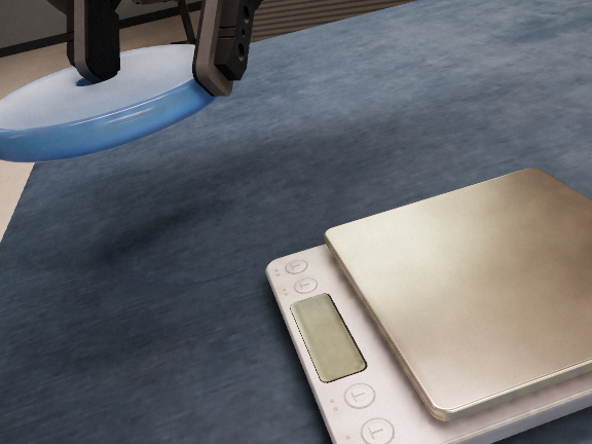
How far back from the lens is the digital scale @ (504,318) in cm? Digits only.

17

How far is point (6,354) away from the blue disc @ (167,88) in cm? Digits only.

13

How far away from the viewer does the blue disc @ (167,88) sit in cm? Digits only.

21

what depth is point (211,209) at
In cm, please. Digits only.

30

Depth reading at point (260,44) in cm? Digits only.

60

I want to know how far point (115,305) is from the digital scale @ (504,318). In cm, please. Digits only.

16

